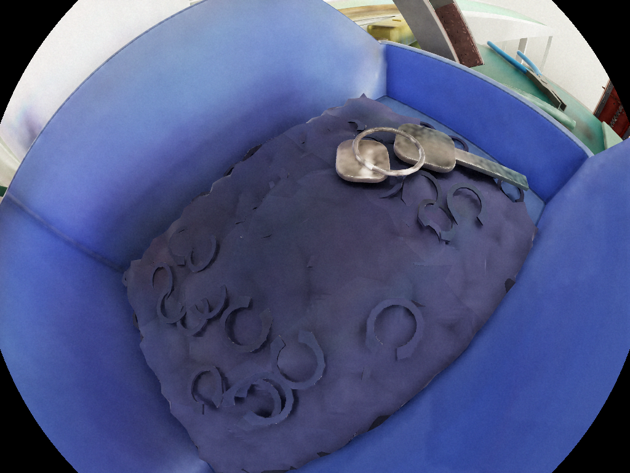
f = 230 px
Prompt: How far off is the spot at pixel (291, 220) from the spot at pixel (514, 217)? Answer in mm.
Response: 84 millimetres

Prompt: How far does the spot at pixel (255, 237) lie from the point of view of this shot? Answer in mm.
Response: 72 millimetres

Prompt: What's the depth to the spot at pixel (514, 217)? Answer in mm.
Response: 65 millimetres

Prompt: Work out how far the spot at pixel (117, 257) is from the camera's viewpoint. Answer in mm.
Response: 83 millimetres

